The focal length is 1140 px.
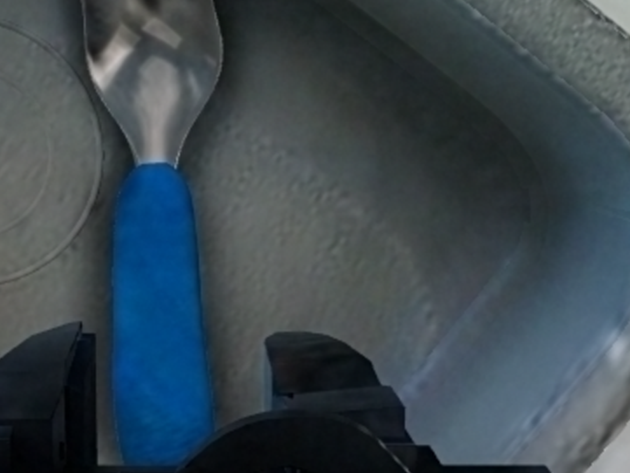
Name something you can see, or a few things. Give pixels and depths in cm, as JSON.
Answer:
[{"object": "blue handled spoon", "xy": [143, 18], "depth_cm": 24.7}]

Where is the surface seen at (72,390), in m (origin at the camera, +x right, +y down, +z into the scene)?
(-0.032, 0.021, 0.150)

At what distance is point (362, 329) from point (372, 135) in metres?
0.04

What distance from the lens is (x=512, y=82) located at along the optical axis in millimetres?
212

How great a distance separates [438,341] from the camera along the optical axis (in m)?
0.27

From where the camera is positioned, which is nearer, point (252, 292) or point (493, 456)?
point (493, 456)

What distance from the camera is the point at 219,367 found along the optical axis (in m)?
0.27

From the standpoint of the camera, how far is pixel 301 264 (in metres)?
0.26

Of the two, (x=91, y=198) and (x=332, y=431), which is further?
(x=91, y=198)

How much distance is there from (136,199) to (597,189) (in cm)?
9.4

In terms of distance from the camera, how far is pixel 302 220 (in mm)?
263

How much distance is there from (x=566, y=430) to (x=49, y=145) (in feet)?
0.42

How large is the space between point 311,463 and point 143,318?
0.12 metres

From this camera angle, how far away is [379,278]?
0.27m

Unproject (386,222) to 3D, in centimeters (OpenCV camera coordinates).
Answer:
(1.6, -0.3, 26.5)

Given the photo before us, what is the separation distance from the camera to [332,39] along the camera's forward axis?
0.26 metres

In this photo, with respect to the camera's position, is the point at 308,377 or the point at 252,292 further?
the point at 252,292

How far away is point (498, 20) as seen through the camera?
188 millimetres
